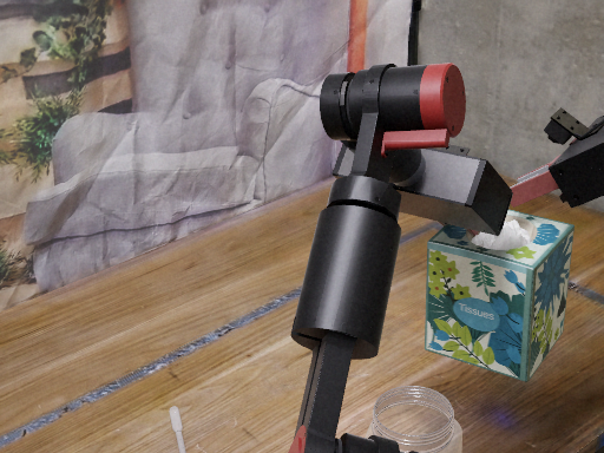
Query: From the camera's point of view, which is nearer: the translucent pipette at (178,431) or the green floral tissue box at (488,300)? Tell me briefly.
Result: The closer one is the green floral tissue box.
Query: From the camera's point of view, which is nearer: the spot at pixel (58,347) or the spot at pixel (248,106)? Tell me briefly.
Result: The closer one is the spot at pixel (58,347).
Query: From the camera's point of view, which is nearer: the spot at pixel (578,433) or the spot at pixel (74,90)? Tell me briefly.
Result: The closer one is the spot at pixel (578,433).
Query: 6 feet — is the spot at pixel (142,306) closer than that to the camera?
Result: yes
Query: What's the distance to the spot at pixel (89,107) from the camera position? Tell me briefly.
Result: 4.5 feet from the camera.
